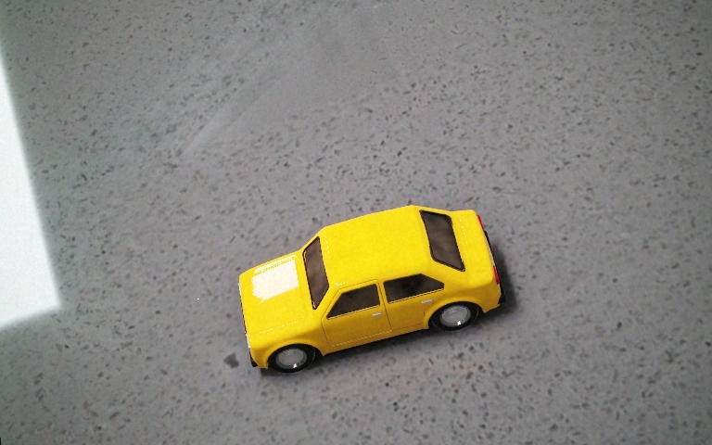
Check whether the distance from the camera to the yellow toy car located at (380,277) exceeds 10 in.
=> yes
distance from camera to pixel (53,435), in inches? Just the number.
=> 29
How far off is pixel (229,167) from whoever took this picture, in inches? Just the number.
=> 32
